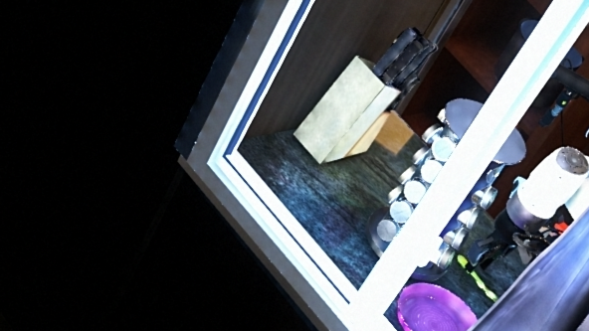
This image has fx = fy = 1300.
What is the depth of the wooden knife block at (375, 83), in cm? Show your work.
Actual size ≈ 34.5 cm
Opposite edges: (316, 158), (419, 29)
Size in pixels = √((419 − 316)² + (158 − 29)²) = 165 px
Depth = focal length × actual size / size in pixels = 1300 × 34.5 / 165 = 271.8 cm
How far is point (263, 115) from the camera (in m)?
2.677
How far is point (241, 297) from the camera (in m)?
2.614
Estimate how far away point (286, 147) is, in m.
2.745
